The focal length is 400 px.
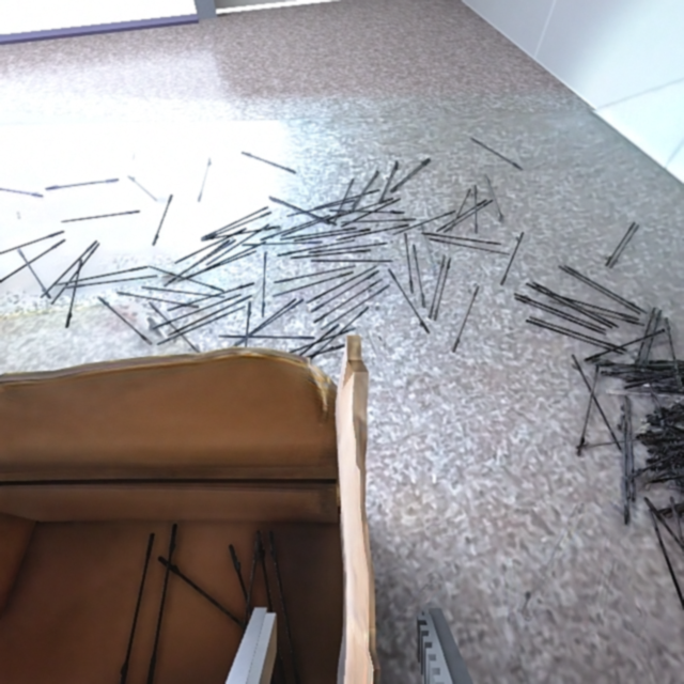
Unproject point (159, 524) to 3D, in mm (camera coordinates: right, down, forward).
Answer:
(-172, 172, 375)

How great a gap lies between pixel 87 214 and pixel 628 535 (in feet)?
2.674

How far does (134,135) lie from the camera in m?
0.747

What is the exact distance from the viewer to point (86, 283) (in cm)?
54.6

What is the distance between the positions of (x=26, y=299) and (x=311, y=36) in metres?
0.907

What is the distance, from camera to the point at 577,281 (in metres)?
0.549

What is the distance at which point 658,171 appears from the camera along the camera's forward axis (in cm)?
68.6

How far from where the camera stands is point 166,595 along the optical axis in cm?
34.4

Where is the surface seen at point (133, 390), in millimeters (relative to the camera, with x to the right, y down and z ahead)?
(-105, 24, 199)

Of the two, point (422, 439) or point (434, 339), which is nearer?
point (422, 439)

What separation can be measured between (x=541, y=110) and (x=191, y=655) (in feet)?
3.304

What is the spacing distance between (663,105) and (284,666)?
37.72 inches

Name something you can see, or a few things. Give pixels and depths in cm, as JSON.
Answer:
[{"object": "open cardboard box", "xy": [78, 562], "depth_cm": 35.7}, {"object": "black rod", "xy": [123, 677], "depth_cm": 31.2}]

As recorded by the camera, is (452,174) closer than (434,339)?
No

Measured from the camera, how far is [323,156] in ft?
2.328

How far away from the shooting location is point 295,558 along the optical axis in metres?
0.359

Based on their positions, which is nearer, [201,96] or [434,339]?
[434,339]

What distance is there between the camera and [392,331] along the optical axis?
1.649ft
